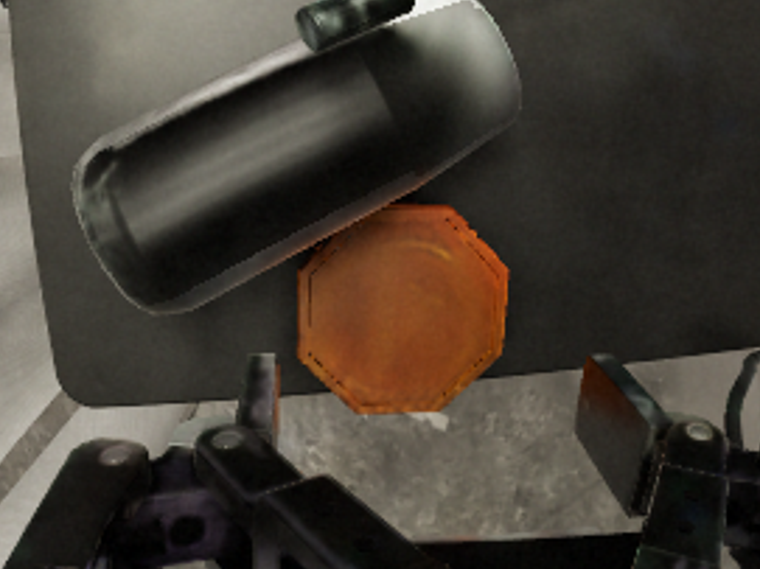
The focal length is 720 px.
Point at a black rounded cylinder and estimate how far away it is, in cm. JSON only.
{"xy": [242, 152], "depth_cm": 16.0}
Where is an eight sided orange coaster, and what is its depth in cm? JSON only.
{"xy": [419, 337], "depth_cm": 21.5}
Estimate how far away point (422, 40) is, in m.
0.159
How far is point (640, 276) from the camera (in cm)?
21.7
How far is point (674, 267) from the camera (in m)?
0.217
